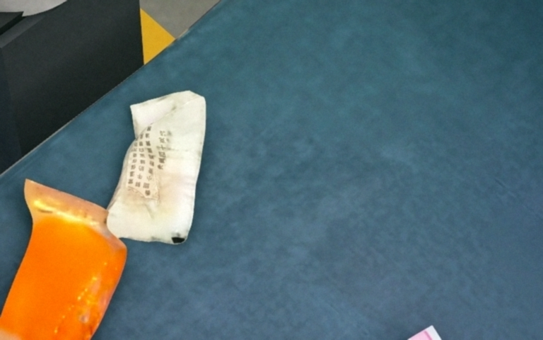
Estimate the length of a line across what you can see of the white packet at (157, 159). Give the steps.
Real size ≈ 11.6 cm
Endpoints: (145, 241), (167, 94)
Size in the image = √((167 − 145)² + (241 − 94)²) = 149 px
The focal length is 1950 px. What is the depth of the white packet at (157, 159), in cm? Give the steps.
Distance = focal length × real size ÷ size in the image = 1950 × 11.6 ÷ 149 = 151.8 cm
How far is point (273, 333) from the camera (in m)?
1.433
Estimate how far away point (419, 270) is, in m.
1.460
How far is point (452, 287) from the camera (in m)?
1.454
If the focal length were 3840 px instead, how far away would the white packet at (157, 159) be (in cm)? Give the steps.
Distance = focal length × real size ÷ size in the image = 3840 × 11.6 ÷ 149 = 299.0 cm
